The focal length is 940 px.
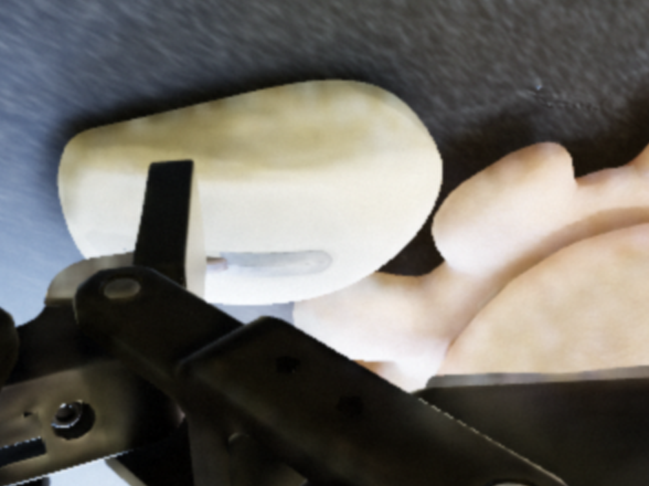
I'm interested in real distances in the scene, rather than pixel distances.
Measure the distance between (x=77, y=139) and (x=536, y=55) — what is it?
115 mm

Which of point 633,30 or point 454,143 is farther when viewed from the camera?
point 454,143

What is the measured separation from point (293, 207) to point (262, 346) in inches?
4.66

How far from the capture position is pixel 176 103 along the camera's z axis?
220 millimetres

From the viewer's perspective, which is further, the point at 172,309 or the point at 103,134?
the point at 103,134

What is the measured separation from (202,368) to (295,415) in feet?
0.042

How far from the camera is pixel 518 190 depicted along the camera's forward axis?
0.249m

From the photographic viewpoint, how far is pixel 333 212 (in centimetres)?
21.6

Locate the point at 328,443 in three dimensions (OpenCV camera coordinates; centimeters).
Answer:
(0.0, 1.8, 8.3)

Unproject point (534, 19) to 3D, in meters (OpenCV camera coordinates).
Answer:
(0.050, -0.053, 0.227)

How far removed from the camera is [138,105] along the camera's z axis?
217 millimetres

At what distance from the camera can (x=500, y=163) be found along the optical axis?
0.254 meters

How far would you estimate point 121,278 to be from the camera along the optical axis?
0.379 feet

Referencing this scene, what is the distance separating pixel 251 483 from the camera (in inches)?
3.99

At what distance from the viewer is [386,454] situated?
82 millimetres

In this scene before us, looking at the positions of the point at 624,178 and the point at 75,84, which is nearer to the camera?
the point at 75,84

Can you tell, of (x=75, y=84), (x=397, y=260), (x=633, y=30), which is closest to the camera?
(x=75, y=84)

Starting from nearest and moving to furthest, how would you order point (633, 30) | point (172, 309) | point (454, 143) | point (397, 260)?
1. point (172, 309)
2. point (633, 30)
3. point (454, 143)
4. point (397, 260)

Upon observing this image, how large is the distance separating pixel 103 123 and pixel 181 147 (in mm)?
23

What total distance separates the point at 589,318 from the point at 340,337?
0.074m

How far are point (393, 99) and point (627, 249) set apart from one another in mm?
81

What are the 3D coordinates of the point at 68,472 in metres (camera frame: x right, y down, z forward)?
(-0.108, 0.097, 0.388)

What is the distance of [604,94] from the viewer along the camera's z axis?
0.259m
